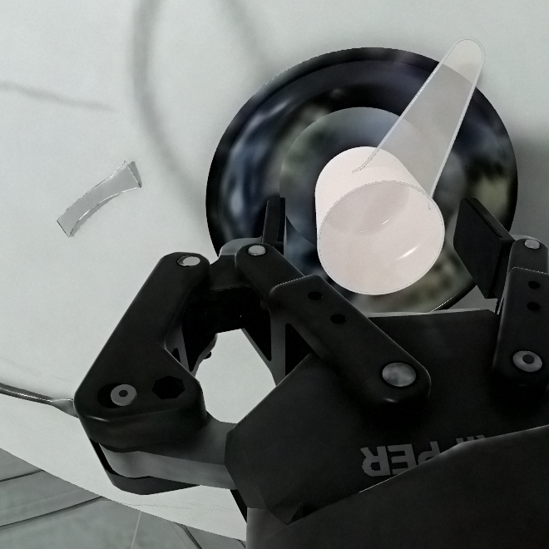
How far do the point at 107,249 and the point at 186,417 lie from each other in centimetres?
17.1

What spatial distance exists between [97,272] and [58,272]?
0.086ft

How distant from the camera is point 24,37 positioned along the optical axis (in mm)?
165

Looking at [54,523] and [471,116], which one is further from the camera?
[54,523]

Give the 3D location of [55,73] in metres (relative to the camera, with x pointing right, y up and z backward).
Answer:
(-0.104, 0.088, -0.175)

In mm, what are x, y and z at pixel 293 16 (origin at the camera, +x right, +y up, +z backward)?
(7, 104, -160)

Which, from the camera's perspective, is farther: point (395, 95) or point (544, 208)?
point (544, 208)

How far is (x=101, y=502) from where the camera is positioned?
1.254 feet

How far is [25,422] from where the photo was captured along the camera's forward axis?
32.9 centimetres

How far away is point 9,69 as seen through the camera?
0.174 metres

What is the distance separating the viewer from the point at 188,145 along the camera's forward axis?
7.60 inches

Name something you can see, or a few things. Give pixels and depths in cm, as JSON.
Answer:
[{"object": "measuring scoop", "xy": [358, 250], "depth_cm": 19.8}]

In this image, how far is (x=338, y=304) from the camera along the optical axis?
0.092 metres

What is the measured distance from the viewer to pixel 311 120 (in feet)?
0.600

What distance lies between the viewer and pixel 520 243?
0.118m

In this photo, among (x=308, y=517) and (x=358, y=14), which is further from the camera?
(x=358, y=14)

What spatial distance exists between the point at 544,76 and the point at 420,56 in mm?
80
